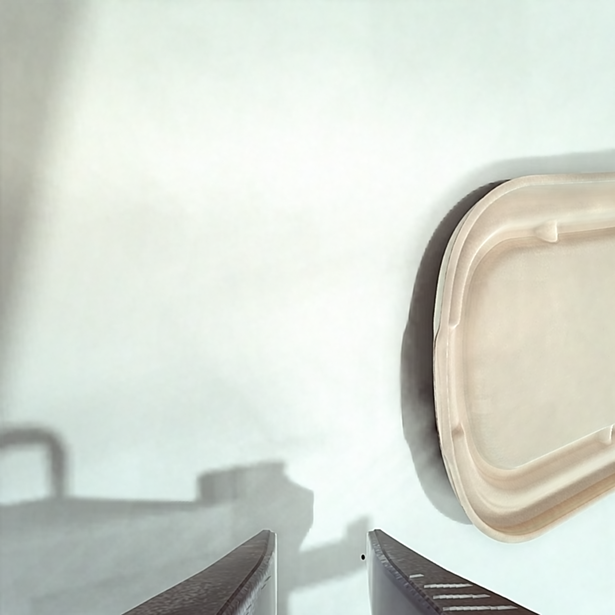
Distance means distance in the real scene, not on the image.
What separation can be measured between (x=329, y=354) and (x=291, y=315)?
0.72 inches

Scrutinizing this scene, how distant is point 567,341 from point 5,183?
0.183 m

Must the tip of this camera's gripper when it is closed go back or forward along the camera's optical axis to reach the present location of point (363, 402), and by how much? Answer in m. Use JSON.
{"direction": "forward", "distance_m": 0.034}

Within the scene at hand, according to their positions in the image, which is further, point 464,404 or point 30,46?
point 464,404

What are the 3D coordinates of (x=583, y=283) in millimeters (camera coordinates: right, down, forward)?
(99, -9, 210)

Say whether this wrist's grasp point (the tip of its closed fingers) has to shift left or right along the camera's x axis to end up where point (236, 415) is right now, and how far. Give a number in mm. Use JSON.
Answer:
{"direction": "left", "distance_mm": 23}

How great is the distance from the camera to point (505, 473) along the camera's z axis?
21.0 cm

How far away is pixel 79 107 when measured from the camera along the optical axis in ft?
0.420

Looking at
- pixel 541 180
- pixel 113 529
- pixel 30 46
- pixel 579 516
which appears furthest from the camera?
pixel 579 516

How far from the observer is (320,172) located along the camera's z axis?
160 millimetres

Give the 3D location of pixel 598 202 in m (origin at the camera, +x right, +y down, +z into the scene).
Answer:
(0.105, -0.038, 0.210)

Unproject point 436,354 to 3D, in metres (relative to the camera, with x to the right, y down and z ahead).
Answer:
(0.038, 0.014, 0.170)

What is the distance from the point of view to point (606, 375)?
0.224 meters

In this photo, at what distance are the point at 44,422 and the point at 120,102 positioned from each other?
0.246 ft

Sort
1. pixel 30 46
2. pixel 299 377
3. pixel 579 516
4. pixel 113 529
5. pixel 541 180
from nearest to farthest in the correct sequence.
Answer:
pixel 30 46 → pixel 113 529 → pixel 299 377 → pixel 541 180 → pixel 579 516

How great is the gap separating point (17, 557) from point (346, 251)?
11.3 centimetres

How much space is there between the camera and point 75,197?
0.427 feet

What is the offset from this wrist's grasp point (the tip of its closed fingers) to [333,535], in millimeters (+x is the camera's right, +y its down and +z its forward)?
(4, 10, 36)

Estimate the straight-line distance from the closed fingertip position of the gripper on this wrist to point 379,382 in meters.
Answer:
0.055

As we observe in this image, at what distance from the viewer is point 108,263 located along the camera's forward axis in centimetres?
13.6

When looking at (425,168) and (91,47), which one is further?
(425,168)

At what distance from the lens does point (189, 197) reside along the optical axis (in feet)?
0.470

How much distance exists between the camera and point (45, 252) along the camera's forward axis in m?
0.129

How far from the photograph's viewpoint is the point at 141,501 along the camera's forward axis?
0.149 metres

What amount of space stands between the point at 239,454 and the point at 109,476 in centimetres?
3.5

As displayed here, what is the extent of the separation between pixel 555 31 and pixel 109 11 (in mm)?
148

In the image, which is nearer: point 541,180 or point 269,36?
point 269,36
